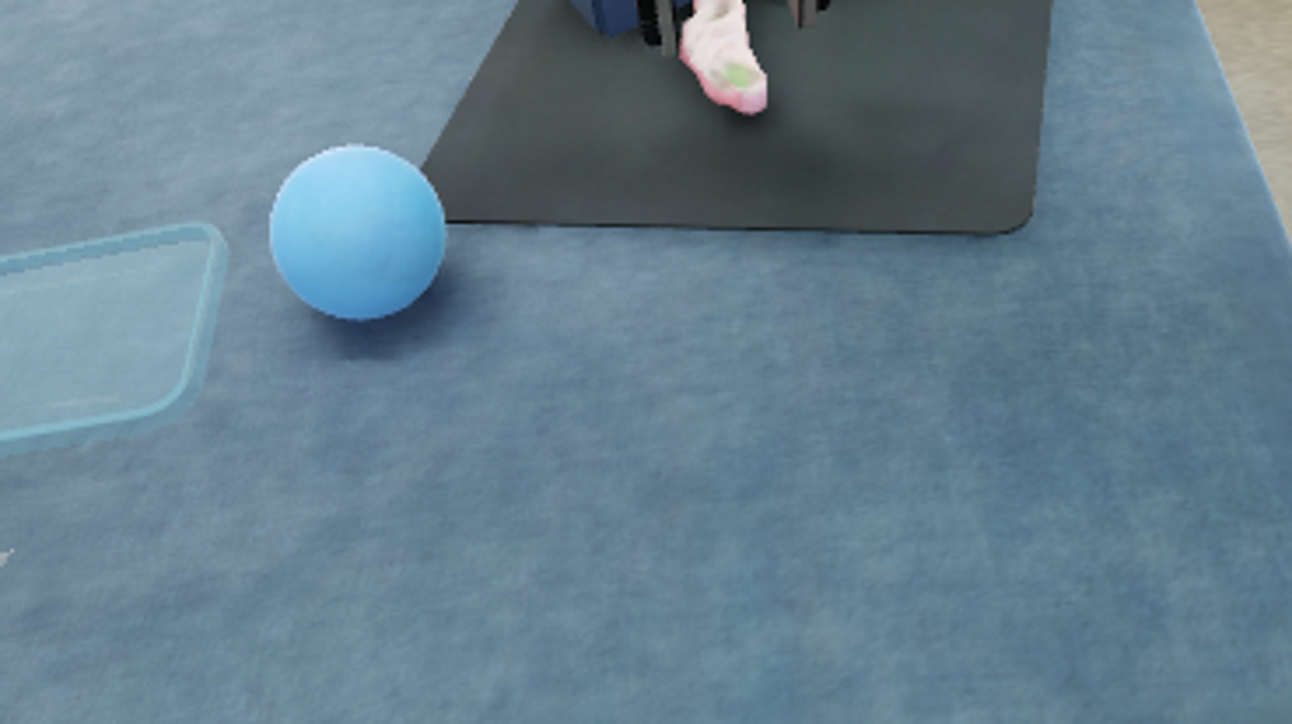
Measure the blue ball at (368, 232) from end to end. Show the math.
Actual size ≈ 6.1 cm
Edges: (269, 232), (443, 232)
Apparent size = 443 - 269 = 174 px
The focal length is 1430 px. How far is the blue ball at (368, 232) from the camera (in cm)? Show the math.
Depth = focal length × actual size / apparent size = 1430 × 6.1 / 174 = 50.1 cm
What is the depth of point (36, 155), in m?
0.660
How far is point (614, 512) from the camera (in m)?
0.442
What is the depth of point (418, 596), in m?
0.430
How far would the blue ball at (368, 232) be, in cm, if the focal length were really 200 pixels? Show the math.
Depth = focal length × actual size / apparent size = 200 × 6.1 / 174 = 7.0 cm
